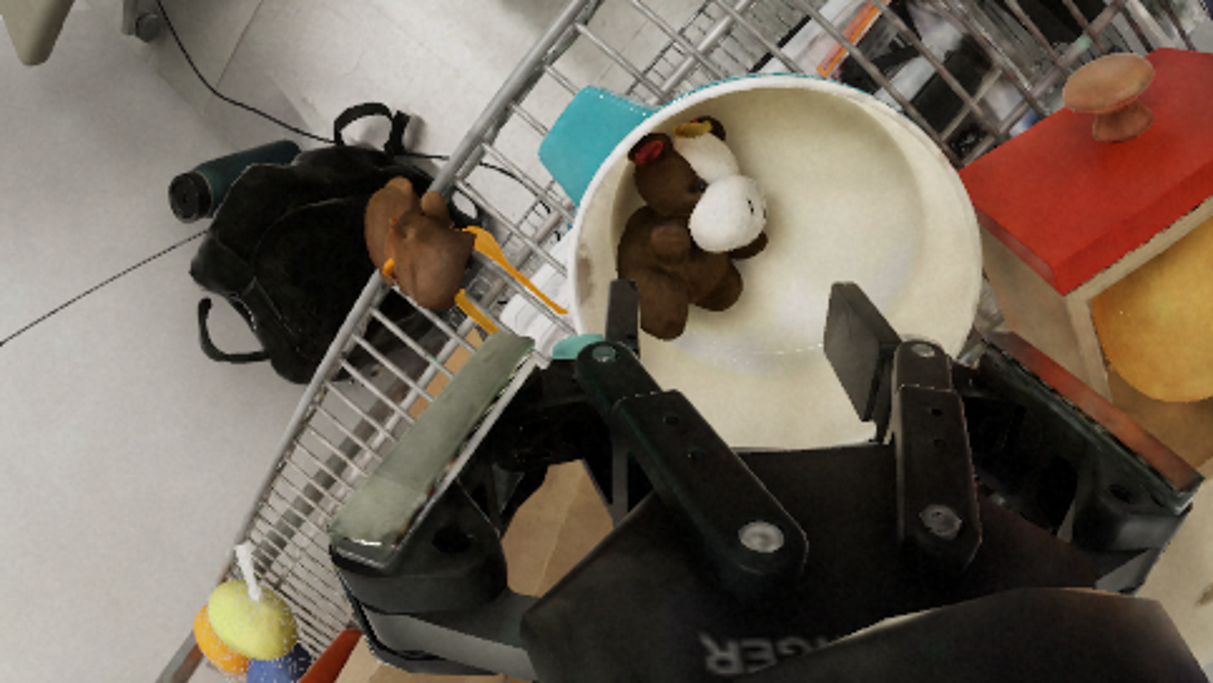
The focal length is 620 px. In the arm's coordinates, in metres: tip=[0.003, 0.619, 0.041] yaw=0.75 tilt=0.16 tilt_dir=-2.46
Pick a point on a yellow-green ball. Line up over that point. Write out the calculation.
Yellow-green ball: at (267, 626)
Spot straight below the gripper: (730, 250)
Offset right in the picture: about -0.301 m
Offset up in the picture: about -0.301 m
Picture right, in the arm's axes = (cos(yaw), sin(yaw)) = (cos(0.75), sin(0.75)) = (0.732, 0.682)
Picture up, in the arm's axes = (-sin(yaw), cos(yaw)) = (-0.682, 0.732)
Move = offset right * picture right + offset up * picture up = -0.301 * (0.732, 0.682) + (-0.301) * (-0.682, 0.732) = (-0.015, -0.426) m
Goal = tip + move = (0.003, 0.619) + (-0.015, -0.426) = (-0.012, 0.193) m
Distance to move = sqrt((-0.015)^2 + (-0.426)^2) = 0.426 m
Lined up before the move (within 0.02 m)? 0.426 >= 0.02, so no
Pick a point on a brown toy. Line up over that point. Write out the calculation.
Brown toy: at (694, 187)
Spot straight below the gripper: (730, 250)
Offset right in the picture: about -0.013 m
Offset up in the picture: about 0.027 m
Picture right, in the arm's axes = (cos(yaw), sin(yaw)) = (cos(0.75), sin(0.75)) = (0.732, 0.682)
Picture up, in the arm's axes = (-sin(yaw), cos(yaw)) = (-0.682, 0.732)
Move = offset right * picture right + offset up * picture up = -0.013 * (0.732, 0.682) + 0.027 * (-0.682, 0.732) = (-0.028, 0.011) m
Goal = tip + move = (0.003, 0.619) + (-0.028, 0.011) = (-0.025, 0.630) m
Distance to move = sqrt((-0.028)^2 + 0.011^2) = 0.030 m
Lined up before the move (within 0.02 m)? 0.030 >= 0.02, so no
